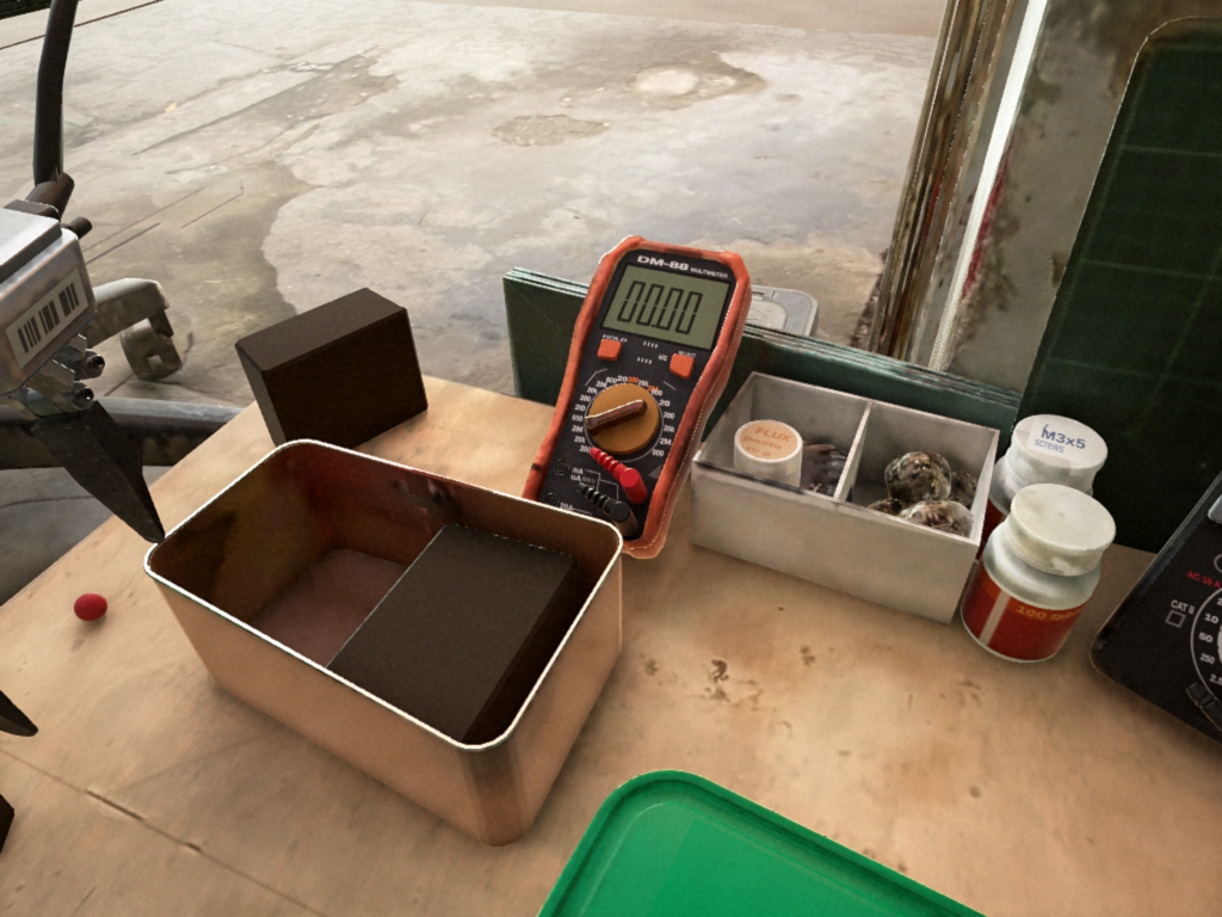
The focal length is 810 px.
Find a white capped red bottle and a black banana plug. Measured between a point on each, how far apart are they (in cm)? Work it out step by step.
White capped red bottle: at (1020, 616), depth ~ 38.2 cm
Black banana plug: at (611, 506), depth ~ 40.9 cm
Gap in the image plane ~ 20.0 cm
Depth gap = 40.9 - 38.2 = 2.7 cm
Total distance = sqrt(gap in the image plane**2 + depth gap**2) = sqrt(20.0**2 + 2.7**2) = 20.2 cm
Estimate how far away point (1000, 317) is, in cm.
42.6
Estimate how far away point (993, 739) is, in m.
0.374
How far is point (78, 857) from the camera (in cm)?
34.5
